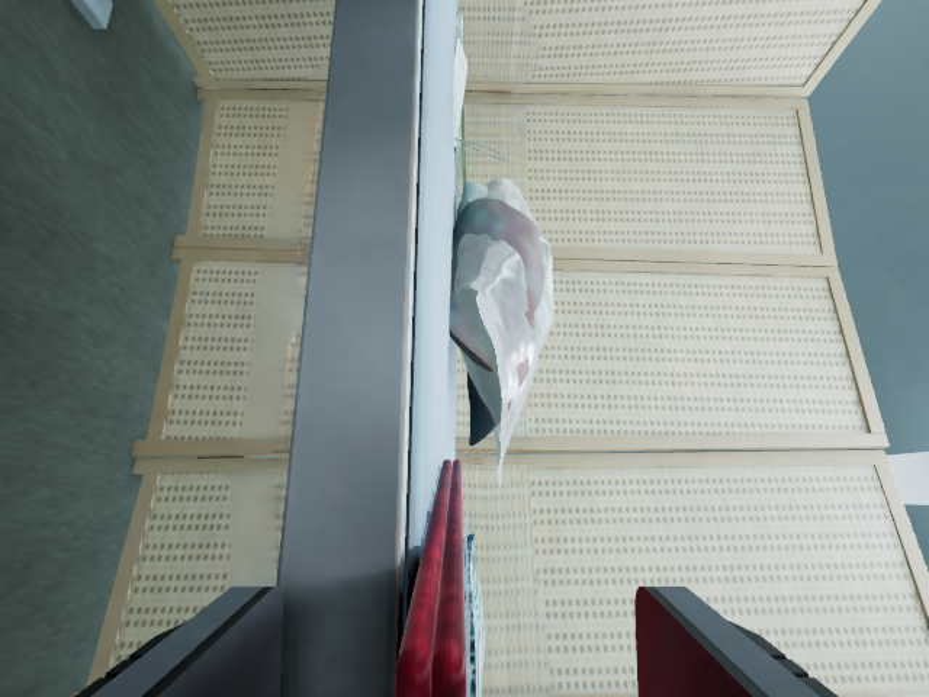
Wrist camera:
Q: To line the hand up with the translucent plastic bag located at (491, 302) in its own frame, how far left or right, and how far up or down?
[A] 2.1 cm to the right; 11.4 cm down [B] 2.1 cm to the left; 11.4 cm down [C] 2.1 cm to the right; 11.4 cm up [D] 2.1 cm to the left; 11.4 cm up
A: [C] 2.1 cm to the right; 11.4 cm up
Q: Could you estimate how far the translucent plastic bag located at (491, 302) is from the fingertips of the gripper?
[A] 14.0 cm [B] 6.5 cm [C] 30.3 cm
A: [C] 30.3 cm
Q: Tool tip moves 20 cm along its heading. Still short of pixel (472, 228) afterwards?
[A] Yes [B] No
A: [A] Yes
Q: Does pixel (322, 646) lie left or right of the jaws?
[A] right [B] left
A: [B] left
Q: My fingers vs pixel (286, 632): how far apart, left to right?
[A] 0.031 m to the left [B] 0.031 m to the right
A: [A] 0.031 m to the left
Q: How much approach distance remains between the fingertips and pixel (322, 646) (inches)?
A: 0.5 in.
